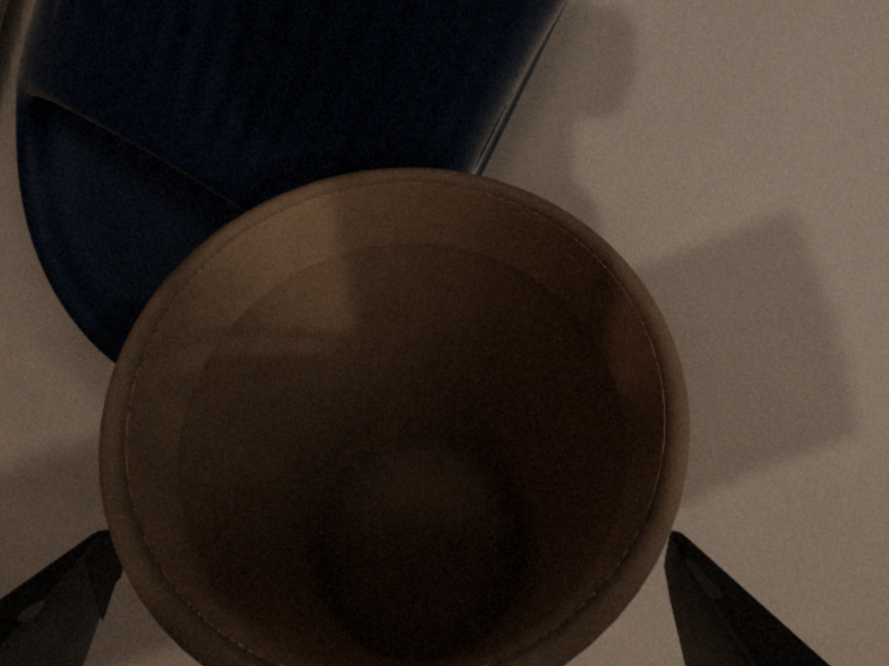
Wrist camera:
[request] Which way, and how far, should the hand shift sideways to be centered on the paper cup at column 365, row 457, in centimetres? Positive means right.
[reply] -1.5
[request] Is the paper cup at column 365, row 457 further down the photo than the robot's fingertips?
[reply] no
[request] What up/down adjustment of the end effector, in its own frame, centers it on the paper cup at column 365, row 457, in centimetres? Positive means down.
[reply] 3.8
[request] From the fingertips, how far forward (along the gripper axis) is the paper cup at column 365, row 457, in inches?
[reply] 2.6
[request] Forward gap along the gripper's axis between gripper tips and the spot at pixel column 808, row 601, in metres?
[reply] 0.068
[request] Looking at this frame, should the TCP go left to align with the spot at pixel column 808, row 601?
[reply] no
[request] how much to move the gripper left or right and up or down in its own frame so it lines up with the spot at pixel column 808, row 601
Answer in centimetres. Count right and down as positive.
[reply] 12.2, 9.6
